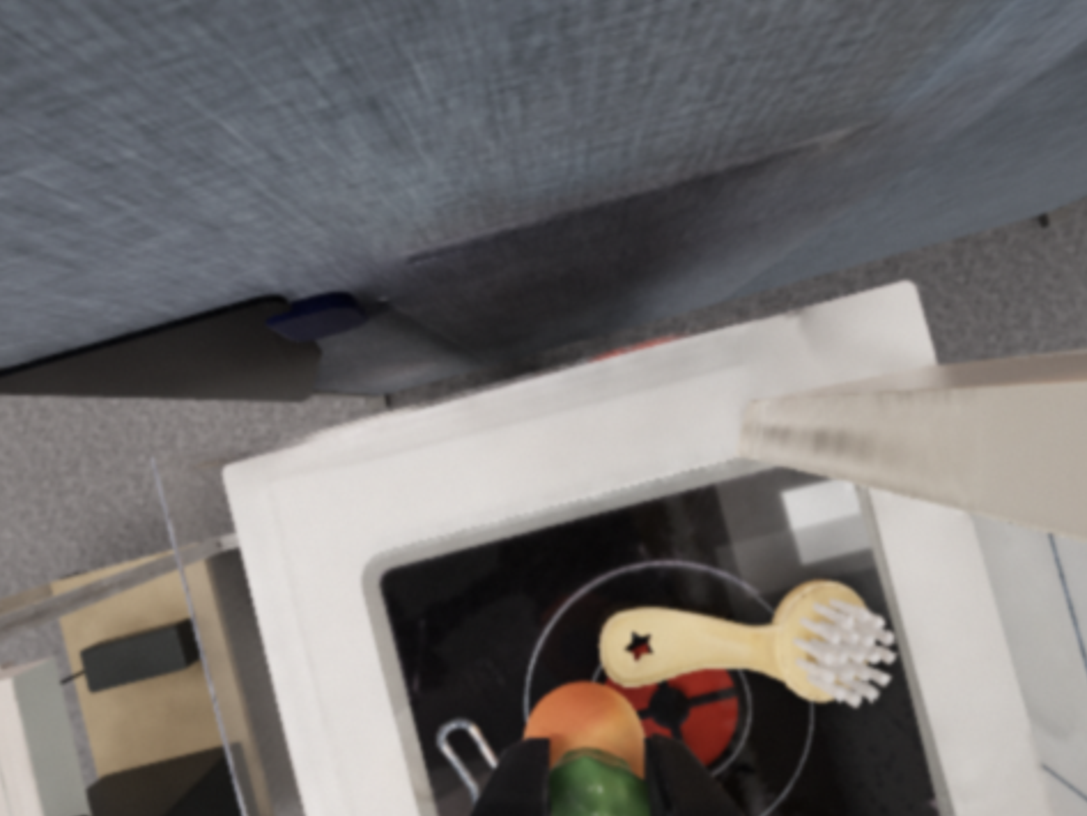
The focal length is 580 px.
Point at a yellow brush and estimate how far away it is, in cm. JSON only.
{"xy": [803, 633], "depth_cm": 19.8}
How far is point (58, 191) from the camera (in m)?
0.158
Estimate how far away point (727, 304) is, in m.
0.855
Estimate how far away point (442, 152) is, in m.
0.193
